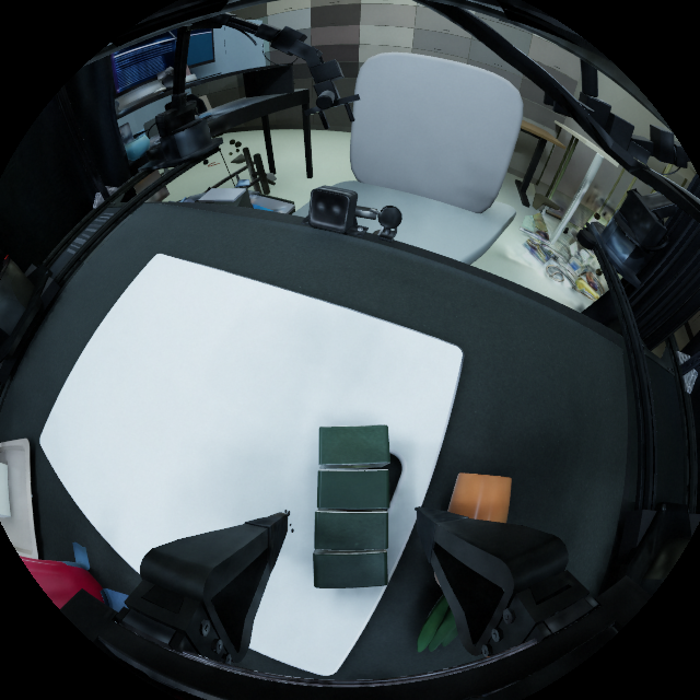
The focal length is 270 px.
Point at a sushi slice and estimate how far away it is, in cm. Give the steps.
Pixel: (368, 454)
Opposite edges: (318, 448), (389, 445)
Size in pixels = √((389 − 318)² + (448 − 445)²) = 71 px
Actual size ≈ 3.7 cm
Distance = focal length × actual size ÷ size in pixels = 270 × 3.7 ÷ 71 = 14.1 cm
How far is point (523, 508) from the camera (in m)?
0.147
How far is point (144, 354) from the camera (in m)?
0.195
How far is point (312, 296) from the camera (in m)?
0.228
